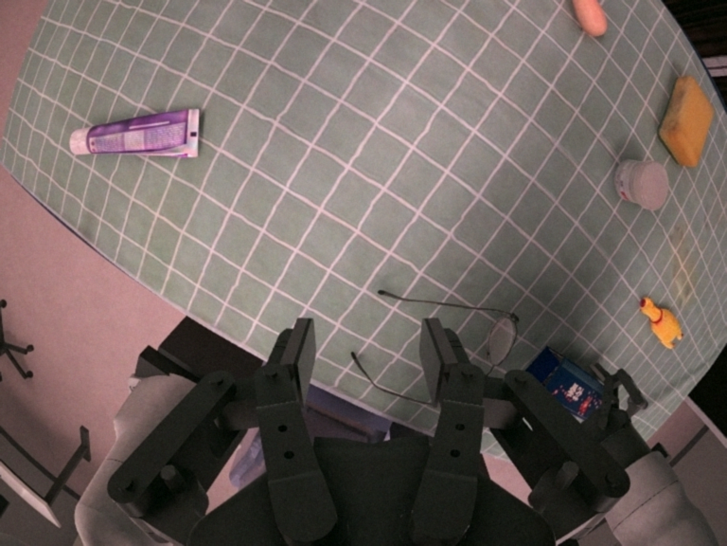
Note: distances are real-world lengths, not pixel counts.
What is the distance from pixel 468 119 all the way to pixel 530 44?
0.113 m

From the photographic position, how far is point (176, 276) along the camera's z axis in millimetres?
321

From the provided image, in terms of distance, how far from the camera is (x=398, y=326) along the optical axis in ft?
1.125

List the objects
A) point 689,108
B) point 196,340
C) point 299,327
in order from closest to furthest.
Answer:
point 299,327, point 689,108, point 196,340

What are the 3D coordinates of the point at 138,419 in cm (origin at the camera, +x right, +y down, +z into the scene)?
(-26.1, 17.0, 28.4)

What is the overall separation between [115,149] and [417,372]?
0.419 metres

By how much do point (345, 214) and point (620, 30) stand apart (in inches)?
15.61

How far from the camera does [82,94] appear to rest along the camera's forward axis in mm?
236

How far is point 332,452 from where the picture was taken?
0.241ft

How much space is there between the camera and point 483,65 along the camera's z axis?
24.4cm

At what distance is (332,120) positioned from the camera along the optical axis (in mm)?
267

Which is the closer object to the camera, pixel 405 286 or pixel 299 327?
pixel 299 327

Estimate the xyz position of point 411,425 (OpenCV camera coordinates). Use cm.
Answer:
(6.5, 20.6, 40.1)

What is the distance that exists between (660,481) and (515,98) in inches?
15.63

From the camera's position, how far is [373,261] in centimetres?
31.5

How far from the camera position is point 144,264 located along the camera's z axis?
12.47 inches

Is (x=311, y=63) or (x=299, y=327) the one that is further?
(x=311, y=63)
